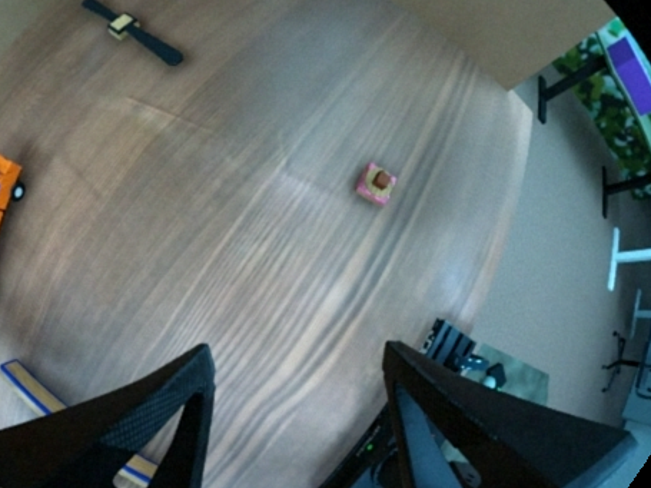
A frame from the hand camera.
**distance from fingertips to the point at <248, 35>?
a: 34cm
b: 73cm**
a: 34cm

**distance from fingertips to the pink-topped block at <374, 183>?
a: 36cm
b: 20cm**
b: 20cm

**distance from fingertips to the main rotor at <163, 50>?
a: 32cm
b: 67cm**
a: 32cm

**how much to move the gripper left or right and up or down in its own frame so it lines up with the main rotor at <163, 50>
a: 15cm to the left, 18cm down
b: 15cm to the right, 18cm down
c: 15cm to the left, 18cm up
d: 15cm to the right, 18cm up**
c: 15cm to the left, 18cm up

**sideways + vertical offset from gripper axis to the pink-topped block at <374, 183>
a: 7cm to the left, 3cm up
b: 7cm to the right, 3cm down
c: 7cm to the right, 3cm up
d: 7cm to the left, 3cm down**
c: 7cm to the right, 3cm up

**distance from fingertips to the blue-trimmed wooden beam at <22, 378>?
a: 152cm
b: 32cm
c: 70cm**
b: 32cm

